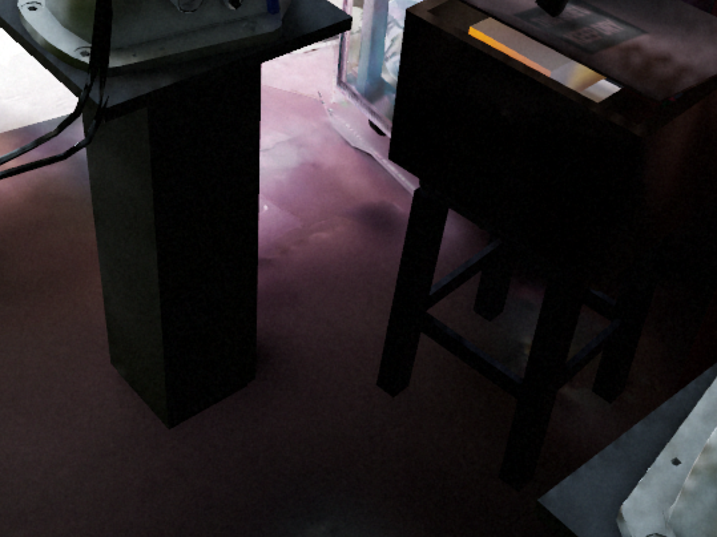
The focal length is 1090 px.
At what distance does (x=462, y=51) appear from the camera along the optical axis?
2.932 ft

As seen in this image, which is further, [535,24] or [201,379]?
[201,379]

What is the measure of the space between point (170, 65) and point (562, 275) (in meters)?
0.377

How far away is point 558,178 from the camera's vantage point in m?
0.883

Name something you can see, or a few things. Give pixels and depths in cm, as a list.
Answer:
- stool [566, 291]: 95.1 cm
- open brown box [607, 192]: 85.3 cm

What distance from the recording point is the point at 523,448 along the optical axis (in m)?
1.088

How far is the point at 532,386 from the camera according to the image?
1.036 meters

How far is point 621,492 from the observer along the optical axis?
1.857 feet

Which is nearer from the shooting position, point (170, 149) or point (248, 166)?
point (170, 149)

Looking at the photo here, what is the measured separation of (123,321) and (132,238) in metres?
0.141

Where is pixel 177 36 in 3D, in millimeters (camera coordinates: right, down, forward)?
(-140, -179, 839)

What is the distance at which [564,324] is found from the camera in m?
0.973

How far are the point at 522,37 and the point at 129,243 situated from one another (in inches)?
15.80

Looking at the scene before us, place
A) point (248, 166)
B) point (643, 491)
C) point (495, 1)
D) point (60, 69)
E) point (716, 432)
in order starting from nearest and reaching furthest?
1. point (716, 432)
2. point (643, 491)
3. point (60, 69)
4. point (495, 1)
5. point (248, 166)

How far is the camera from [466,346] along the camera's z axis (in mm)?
1096

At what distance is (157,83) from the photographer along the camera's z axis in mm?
808

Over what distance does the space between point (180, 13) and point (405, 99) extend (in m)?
0.229

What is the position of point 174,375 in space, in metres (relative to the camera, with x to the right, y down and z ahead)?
(-0.184, 0.107, 1.092)
